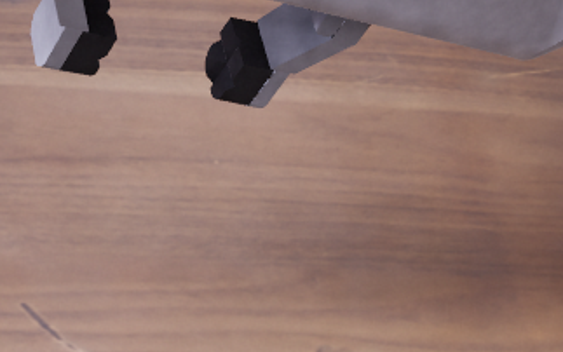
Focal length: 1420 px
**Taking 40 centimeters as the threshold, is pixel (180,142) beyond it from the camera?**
Yes

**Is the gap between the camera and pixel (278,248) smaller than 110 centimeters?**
Yes

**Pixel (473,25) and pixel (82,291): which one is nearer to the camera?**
Pixel (473,25)

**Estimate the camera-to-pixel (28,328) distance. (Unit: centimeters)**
Around 52.8 centimeters

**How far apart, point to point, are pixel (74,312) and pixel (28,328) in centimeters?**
Around 1.7 centimeters

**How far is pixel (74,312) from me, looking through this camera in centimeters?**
Around 53.1 centimeters

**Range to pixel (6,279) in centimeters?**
Around 54.0 centimeters

